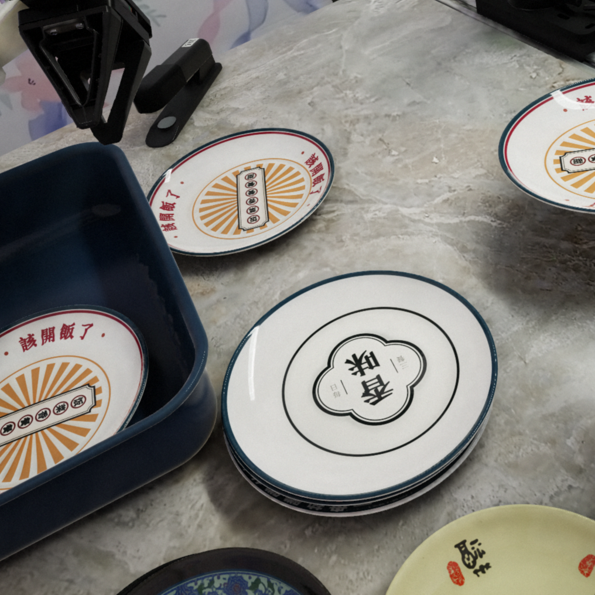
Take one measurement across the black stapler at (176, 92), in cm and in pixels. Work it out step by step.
Physical span ≈ 6.7 cm
Opposite edges: (147, 73), (197, 106)
Apparent span = √((197 − 147)² + (106 − 73)²) = 60 px
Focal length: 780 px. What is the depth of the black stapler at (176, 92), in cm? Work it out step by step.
Depth = focal length × physical span ÷ apparent span = 780 × 6.7 ÷ 60 = 87.1 cm
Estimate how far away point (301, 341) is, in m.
0.545
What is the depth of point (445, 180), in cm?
67.7
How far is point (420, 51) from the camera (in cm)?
85.6
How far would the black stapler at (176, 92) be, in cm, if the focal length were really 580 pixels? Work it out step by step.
Depth = focal length × physical span ÷ apparent span = 580 × 6.7 ÷ 60 = 64.8 cm
